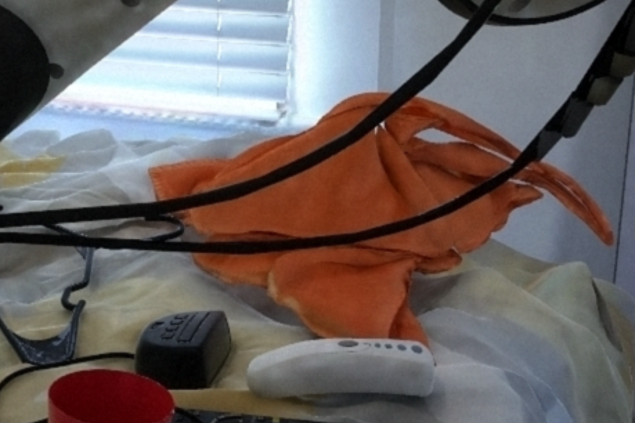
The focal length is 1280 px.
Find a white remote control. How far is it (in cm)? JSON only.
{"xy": [300, 361], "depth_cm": 93.5}
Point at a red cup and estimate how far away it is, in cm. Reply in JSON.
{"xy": [94, 418], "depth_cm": 81.0}
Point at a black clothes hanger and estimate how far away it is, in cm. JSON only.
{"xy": [64, 343], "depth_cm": 105.8}
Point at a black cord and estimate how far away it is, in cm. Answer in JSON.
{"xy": [101, 355], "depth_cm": 102.6}
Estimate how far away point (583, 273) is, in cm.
132.7
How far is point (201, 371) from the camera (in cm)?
97.4
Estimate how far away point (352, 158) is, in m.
1.185
